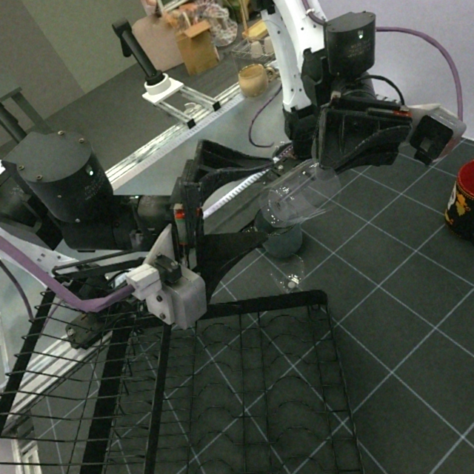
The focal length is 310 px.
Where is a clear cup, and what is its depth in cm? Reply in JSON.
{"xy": [297, 198], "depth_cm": 31.5}
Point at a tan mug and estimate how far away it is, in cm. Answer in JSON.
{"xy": [249, 82], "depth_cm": 104.9}
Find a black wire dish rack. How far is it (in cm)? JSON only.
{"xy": [115, 372], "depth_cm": 58.2}
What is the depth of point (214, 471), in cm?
47.8
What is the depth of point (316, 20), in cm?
46.6
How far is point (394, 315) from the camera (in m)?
0.539
